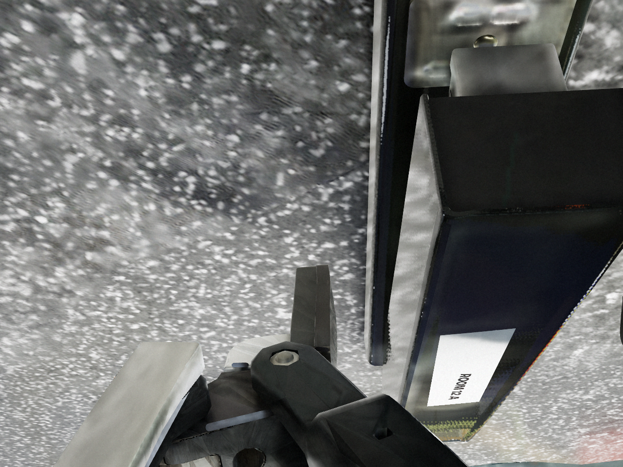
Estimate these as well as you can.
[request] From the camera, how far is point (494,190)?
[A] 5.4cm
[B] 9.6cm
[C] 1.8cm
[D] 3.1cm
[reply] B
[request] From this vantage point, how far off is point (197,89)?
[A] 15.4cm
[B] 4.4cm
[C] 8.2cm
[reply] A
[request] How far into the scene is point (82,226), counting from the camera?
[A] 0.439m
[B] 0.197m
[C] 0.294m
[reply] B
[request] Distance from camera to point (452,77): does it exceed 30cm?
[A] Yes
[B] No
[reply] B
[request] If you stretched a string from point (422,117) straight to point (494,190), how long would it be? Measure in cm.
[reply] 1.5cm
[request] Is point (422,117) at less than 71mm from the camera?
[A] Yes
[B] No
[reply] B
